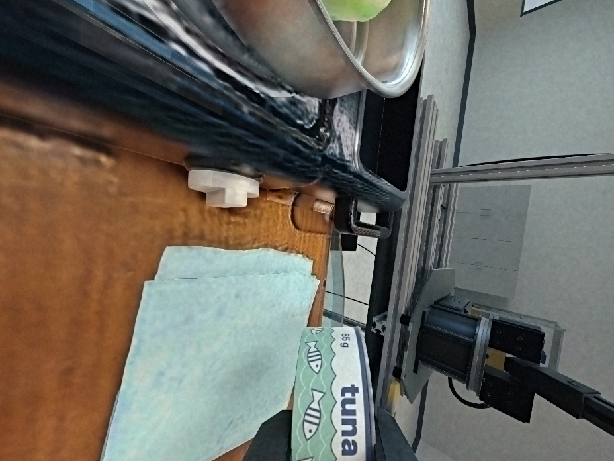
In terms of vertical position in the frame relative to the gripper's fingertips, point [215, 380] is further up.
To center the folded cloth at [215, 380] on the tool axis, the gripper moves 0.062 m to the left and 0.001 m up.
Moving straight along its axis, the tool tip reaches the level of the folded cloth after 0.024 m.
